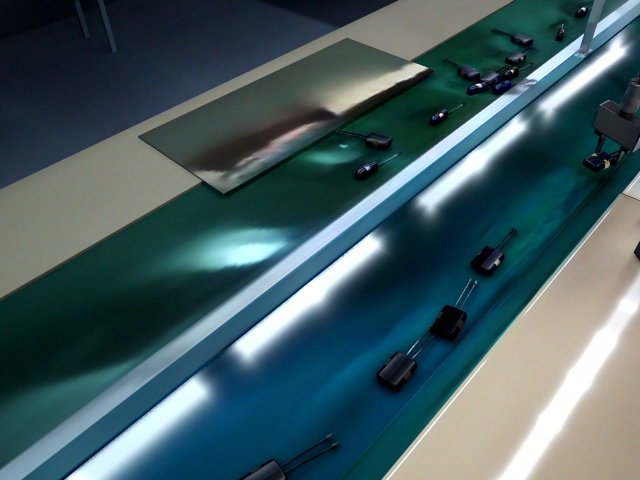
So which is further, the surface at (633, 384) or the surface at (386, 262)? The surface at (386, 262)
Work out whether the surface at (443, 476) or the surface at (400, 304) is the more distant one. The surface at (400, 304)
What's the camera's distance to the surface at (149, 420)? 1.17 m
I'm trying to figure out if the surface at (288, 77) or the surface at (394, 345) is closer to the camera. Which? The surface at (394, 345)
